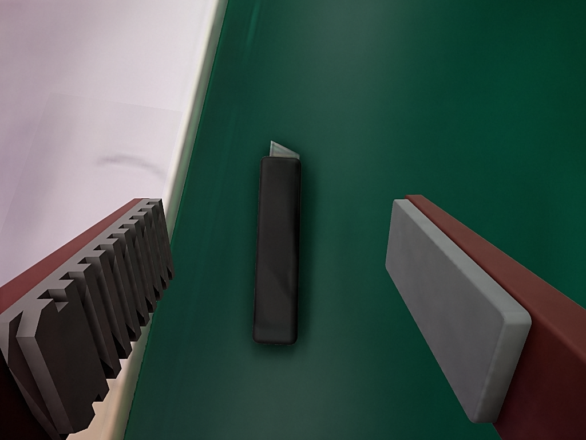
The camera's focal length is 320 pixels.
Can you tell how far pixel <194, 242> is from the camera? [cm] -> ~18.1 cm
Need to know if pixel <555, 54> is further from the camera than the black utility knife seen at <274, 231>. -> Yes
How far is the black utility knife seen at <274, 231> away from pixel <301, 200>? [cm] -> ~2.9 cm
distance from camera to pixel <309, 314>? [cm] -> ~17.3 cm
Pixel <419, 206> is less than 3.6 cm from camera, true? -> No
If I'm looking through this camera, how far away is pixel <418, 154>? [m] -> ~0.193 m
